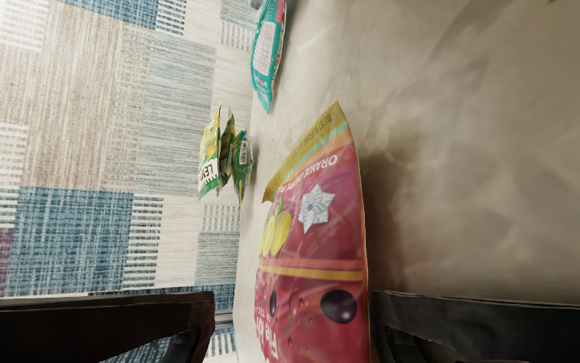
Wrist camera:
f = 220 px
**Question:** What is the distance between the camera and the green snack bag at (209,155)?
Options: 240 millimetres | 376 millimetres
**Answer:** 376 millimetres

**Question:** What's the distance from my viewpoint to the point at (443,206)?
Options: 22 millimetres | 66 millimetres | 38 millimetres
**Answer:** 66 millimetres

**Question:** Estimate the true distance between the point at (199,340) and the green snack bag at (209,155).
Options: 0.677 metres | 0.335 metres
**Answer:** 0.335 metres

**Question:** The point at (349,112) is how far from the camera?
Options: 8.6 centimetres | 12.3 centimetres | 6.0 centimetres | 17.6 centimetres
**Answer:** 12.3 centimetres

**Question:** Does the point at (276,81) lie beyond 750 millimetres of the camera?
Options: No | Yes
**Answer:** No

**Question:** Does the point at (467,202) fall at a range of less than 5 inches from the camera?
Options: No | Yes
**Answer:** Yes

